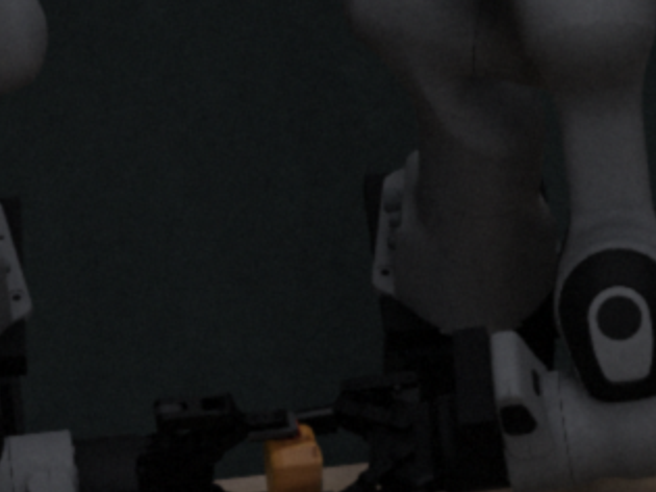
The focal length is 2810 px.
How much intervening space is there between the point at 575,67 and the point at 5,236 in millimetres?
792

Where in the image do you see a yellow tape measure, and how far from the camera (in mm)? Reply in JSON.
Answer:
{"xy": [300, 463], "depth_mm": 2061}

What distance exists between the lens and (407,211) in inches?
100.48

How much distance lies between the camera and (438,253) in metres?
2.525

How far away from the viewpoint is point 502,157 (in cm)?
242.6

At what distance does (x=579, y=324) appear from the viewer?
6.624 feet

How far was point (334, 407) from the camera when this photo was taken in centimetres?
212.9

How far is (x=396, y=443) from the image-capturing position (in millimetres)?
2095

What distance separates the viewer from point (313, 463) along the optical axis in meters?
2.062

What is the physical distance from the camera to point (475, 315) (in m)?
2.554

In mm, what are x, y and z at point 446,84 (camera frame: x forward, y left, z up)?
(2383, -100, 136)

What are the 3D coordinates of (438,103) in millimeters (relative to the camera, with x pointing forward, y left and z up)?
(2394, -94, 121)
